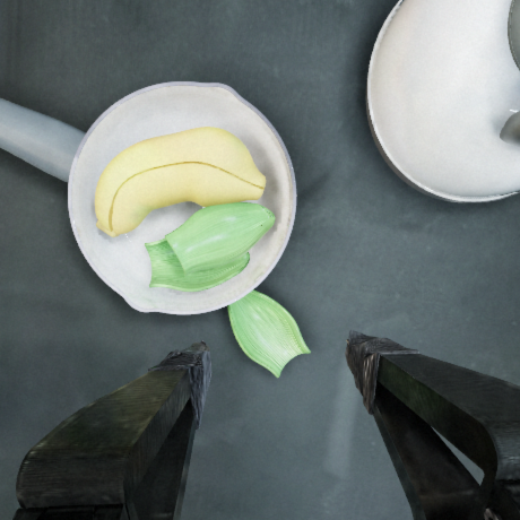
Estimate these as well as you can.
Need to align with the yellow toy food at column 199, row 173: what's my horizontal and vertical correction? A rough figure will do. -> Left by 3 centimetres, then up by 5 centimetres.
The gripper should point straight at the white rounded container at column 464, row 80. How far must it move in each in-plane direction? A rough figure will do. -> Right by 8 centimetres, then up by 9 centimetres.
I need to line up with pixel column 52, row 121. How far sideways? A rough figure will do. -> Left by 11 centimetres.
Project the fingertip-to-white rounded container at column 464, row 80 vector onto the approach axis: how long is it? A rough figure will do. -> About 6 centimetres.
Estimate how much forward motion is left before the fingertips come level with the yellow toy food at column 199, row 173. A rough figure will do. -> About 7 centimetres.
